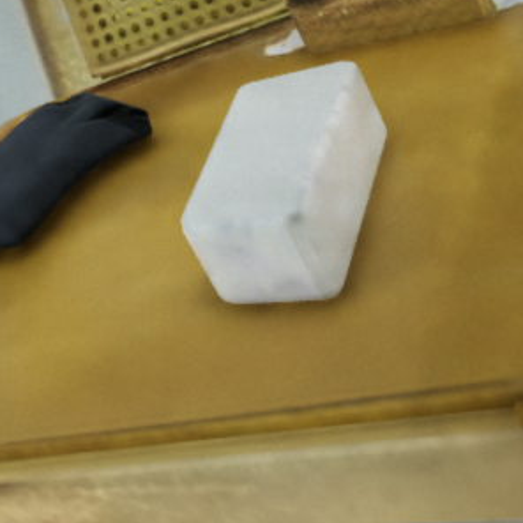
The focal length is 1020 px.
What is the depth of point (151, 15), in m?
0.77
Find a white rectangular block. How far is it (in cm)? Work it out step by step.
Location: (276, 145)
Endpoints: (207, 158), (367, 204)
Span in the image = √((367 − 207)² + (204 − 158)²) = 166 px
Physical span ≈ 7.2 cm
Distance = focal length × physical span ÷ span in the image = 1020 × 7.2 ÷ 166 = 44.2 cm
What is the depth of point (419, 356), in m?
0.34
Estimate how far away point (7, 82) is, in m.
1.04
